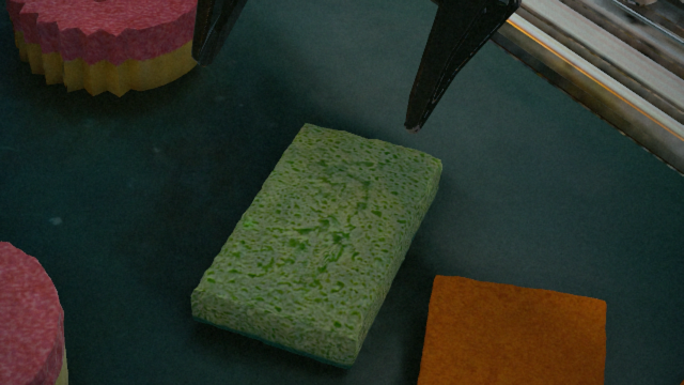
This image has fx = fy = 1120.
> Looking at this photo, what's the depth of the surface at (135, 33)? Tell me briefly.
The surface at (135, 33) sits about 54.4 cm away.
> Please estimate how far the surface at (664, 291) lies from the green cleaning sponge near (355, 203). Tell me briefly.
13.6 cm
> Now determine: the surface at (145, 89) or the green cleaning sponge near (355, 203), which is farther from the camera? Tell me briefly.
That's the surface at (145, 89).
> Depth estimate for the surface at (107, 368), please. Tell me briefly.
Around 43.5 cm.
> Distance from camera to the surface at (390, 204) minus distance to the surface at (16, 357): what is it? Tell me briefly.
The surface at (390, 204) is 8.6 cm farther back.
